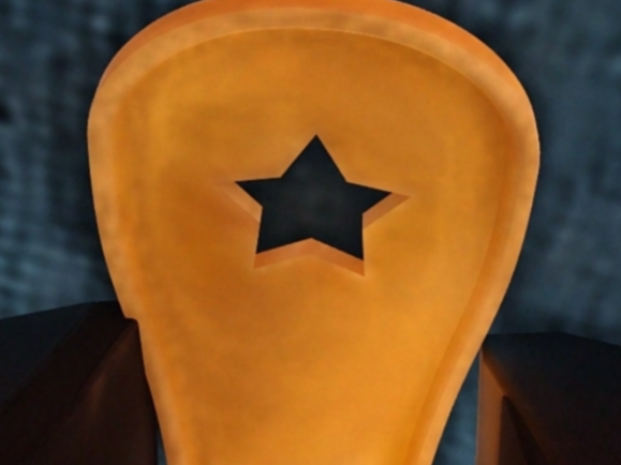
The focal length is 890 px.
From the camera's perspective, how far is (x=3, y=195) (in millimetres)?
68

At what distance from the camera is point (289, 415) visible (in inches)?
2.73

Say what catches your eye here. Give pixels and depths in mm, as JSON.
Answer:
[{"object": "yellow brush", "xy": [309, 380], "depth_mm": 68}]

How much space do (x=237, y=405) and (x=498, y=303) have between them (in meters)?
0.02

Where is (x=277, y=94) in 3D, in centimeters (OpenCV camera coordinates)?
(-0.2, -0.8, 5.1)

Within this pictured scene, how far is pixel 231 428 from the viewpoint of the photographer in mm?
69

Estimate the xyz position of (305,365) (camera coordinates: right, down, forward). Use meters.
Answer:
(0.000, 0.010, 0.067)

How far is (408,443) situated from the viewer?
2.68 inches

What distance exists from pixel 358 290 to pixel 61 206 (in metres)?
0.02

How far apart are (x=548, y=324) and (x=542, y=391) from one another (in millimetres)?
20

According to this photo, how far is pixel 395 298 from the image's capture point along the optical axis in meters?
0.06

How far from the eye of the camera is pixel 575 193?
64 mm

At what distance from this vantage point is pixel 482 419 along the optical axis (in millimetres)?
62

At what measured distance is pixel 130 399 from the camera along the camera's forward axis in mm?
61
